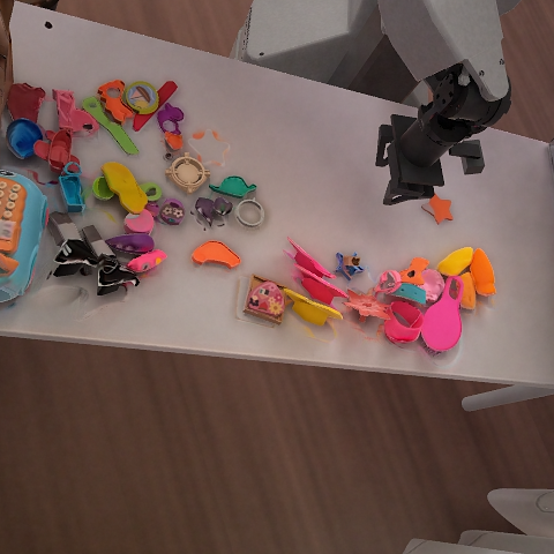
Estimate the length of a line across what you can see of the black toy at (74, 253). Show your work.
Real span ≈ 6.9 cm
Endpoints: (72, 220), (76, 272)
Apparent span = √((76 - 72)² + (272 - 220)²) = 52 px
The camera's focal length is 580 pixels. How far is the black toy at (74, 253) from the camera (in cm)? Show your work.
Distance from the camera = focal length · real span / apparent span = 580 · 6.9 / 52 = 77.0 cm
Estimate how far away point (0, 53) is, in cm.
64.8
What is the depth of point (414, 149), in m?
0.749
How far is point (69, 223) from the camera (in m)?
0.735
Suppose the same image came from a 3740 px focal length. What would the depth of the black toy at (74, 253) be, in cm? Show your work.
Distance from the camera = focal length · real span / apparent span = 3740 · 6.9 / 52 = 496.3 cm
